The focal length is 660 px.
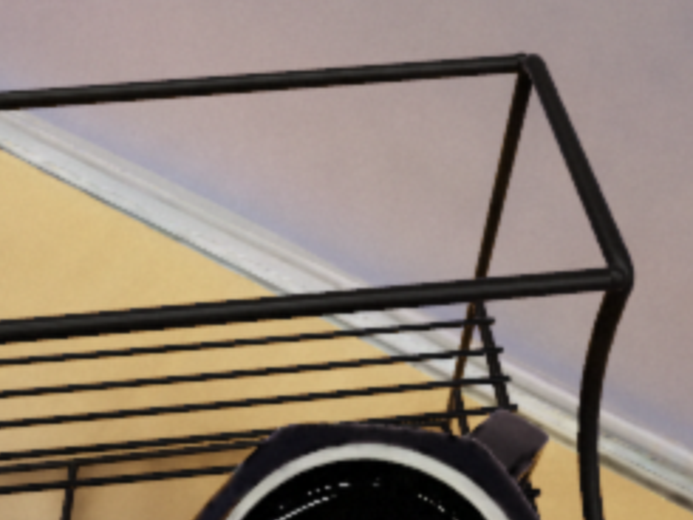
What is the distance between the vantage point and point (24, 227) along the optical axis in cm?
49.1

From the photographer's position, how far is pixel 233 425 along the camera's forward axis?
38.4cm

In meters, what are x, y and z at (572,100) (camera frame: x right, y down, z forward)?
(0.095, -0.065, 0.278)

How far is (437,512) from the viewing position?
0.09 meters

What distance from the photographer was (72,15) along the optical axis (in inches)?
17.66

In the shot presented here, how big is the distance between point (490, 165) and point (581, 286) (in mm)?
198

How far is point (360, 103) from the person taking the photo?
0.35 metres

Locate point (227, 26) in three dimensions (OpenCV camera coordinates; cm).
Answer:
(-6.4, -12.5, 37.0)

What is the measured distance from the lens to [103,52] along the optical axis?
457mm

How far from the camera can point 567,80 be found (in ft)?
0.90

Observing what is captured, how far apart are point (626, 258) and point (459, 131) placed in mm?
196

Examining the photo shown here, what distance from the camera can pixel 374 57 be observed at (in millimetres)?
325

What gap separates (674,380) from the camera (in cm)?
35.1

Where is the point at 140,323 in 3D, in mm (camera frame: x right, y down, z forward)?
(-42, 13, 133)
